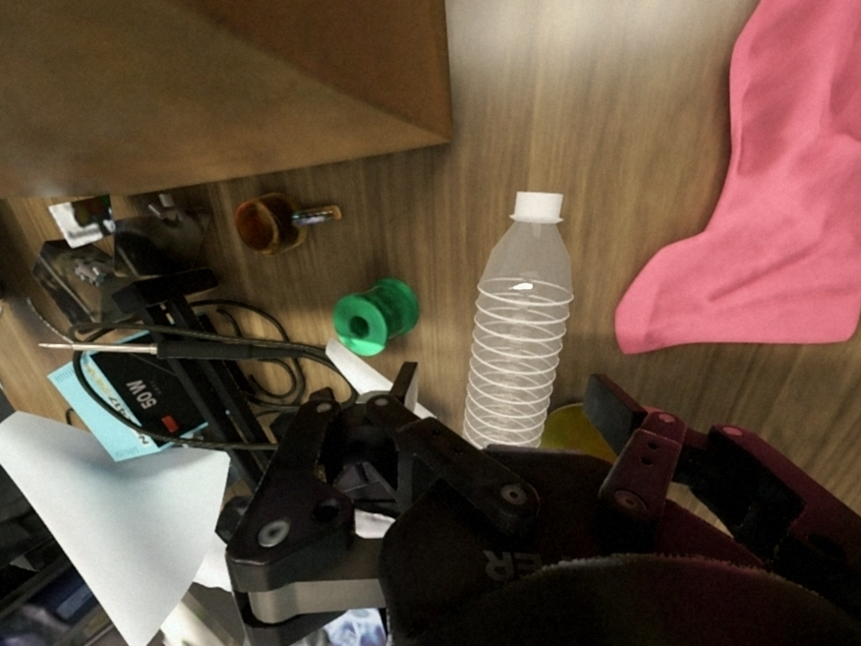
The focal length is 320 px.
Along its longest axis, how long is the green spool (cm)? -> 7.1 centimeters end to end.
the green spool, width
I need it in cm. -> Somewhere near 4.3 centimeters.
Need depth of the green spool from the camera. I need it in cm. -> Its depth is about 25.9 centimeters.
